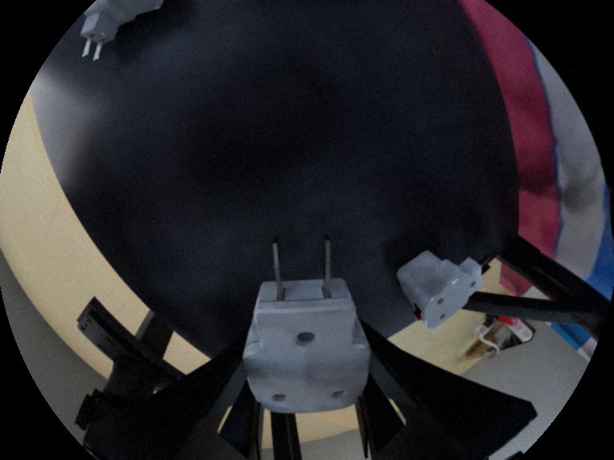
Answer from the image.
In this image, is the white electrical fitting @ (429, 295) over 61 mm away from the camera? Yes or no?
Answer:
Yes.
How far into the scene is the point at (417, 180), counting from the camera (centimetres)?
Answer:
Roughly 14.3 cm.
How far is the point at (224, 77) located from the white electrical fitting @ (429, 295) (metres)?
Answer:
Roughly 0.196 m.
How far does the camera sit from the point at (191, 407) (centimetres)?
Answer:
Roughly 3.0 cm.
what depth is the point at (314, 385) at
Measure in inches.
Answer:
Roughly 2.4 in.
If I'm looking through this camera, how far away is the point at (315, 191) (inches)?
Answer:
Roughly 5.4 in.
